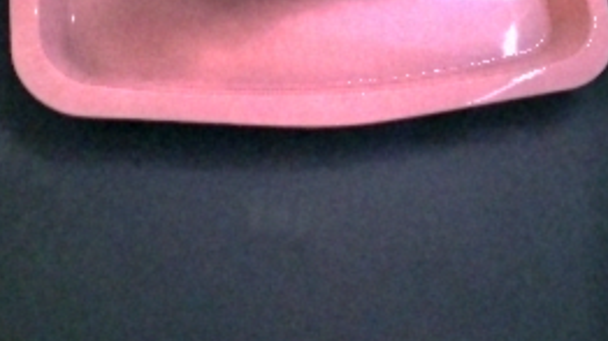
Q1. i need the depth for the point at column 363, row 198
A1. 20.0 cm.

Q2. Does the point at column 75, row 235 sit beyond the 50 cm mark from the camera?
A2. No.

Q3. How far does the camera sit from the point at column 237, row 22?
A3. 20.7 cm.

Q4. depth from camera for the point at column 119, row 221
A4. 18.9 cm.

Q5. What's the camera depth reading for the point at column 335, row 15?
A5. 21.1 cm.

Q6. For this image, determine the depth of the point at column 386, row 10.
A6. 21.4 cm.

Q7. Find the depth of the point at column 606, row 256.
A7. 20.4 cm.

